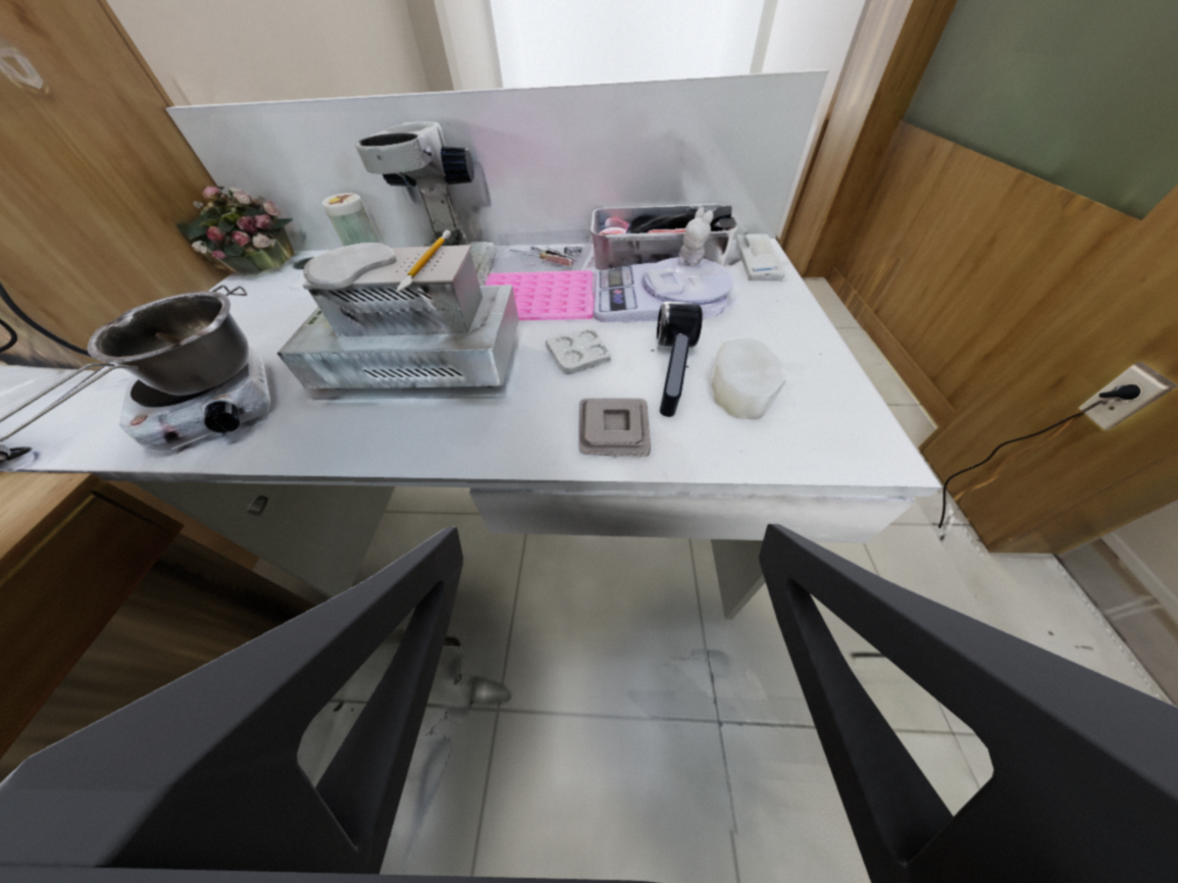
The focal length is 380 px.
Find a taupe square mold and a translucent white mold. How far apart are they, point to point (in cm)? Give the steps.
Taupe square mold: pixel (620, 425), depth ≈ 43.2 cm
Translucent white mold: pixel (748, 397), depth ≈ 41.9 cm
Offset in the image plane ≈ 14.3 cm
Depth offset = 43.2 - 41.9 = 1.3 cm
Total distance = √(offset in the image plane² + depth offset²) = √(14.3² + 1.3²) = 14.4 cm
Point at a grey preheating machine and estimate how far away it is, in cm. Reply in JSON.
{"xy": [462, 314], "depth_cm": 43.2}
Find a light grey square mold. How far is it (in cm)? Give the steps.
Position in the image: (565, 353)
Edges: (552, 358), (602, 343)
Span in the image = √((602 - 552)² + (358 - 343)²) = 52 px
True span ≈ 7.4 cm
Depth = focal length · true span / span in the image = 380 · 7.4 / 52 = 54.1 cm
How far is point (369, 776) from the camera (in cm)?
7.7
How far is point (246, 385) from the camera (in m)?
0.452
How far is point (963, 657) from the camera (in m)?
0.053
